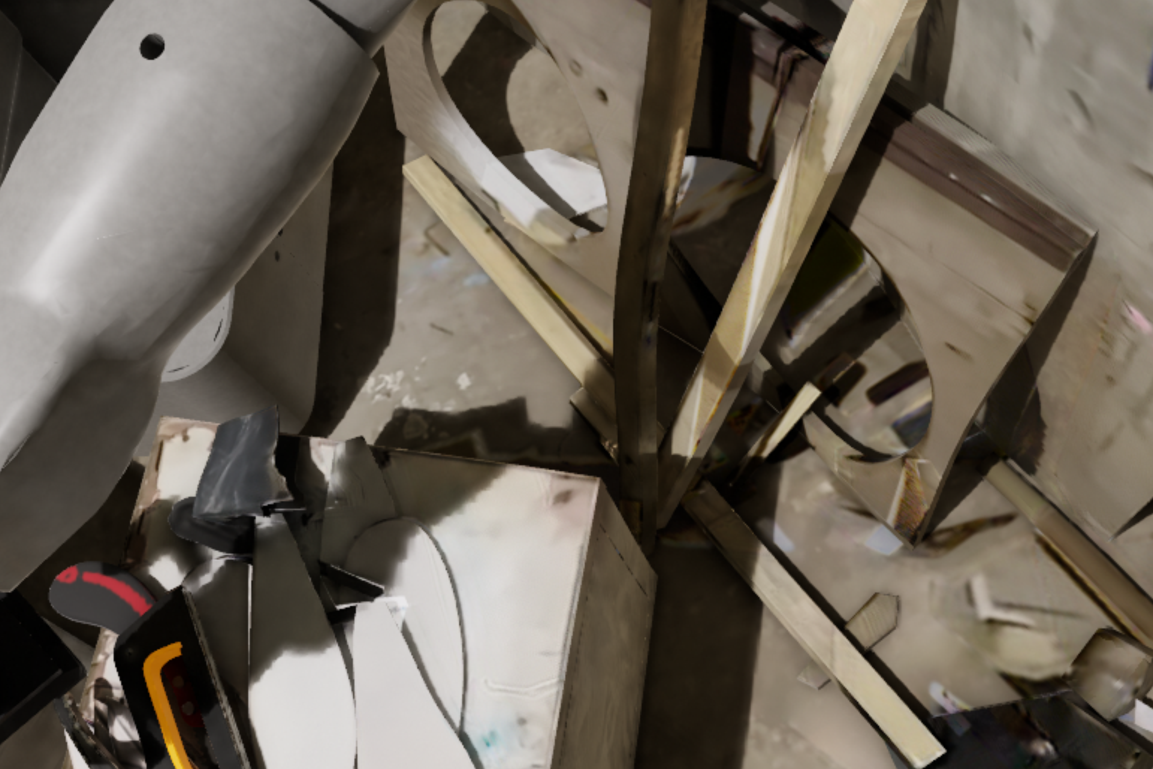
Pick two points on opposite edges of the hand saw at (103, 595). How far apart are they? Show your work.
Actual size ~ 4.1 cm
Edge pixels: (89, 623), (118, 566)
Apparent size = sqrt((118 - 89)**2 + (623 - 566)**2) = 64 px
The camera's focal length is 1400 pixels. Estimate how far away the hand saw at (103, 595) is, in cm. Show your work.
Distance from the camera = focal length * actual size / apparent size = 1400 * 4.1 / 64 = 89.7 cm
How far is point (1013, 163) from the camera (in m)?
0.814
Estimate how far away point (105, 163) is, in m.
0.524
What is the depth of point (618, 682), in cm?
103.0
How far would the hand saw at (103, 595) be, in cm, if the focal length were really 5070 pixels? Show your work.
Distance from the camera = focal length * actual size / apparent size = 5070 * 4.1 / 64 = 324.8 cm
